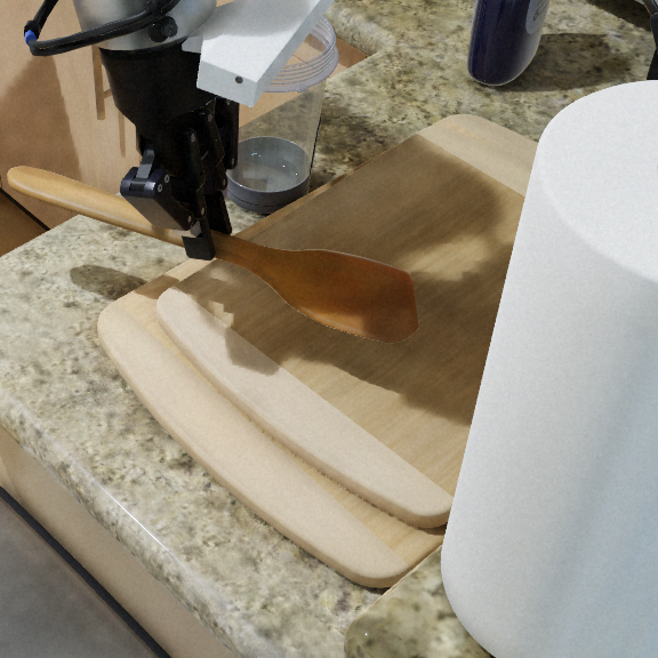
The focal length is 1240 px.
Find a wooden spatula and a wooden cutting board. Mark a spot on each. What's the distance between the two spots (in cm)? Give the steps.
Wooden spatula: pixel (370, 301), depth ≈ 86.7 cm
Wooden cutting board: pixel (354, 526), depth ≈ 81.5 cm
Difference across the image ≈ 15.0 cm
Depth difference = 86.7 − 81.5 = 5.2 cm
Straight-line distance = √(difference across the image² + depth difference²) = √(15.0² + 5.2²) = 15.9 cm
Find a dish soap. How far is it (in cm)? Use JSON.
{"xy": [520, 27], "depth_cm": 115.0}
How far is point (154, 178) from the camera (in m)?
0.801
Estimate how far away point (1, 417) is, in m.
0.906
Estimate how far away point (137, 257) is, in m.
1.013
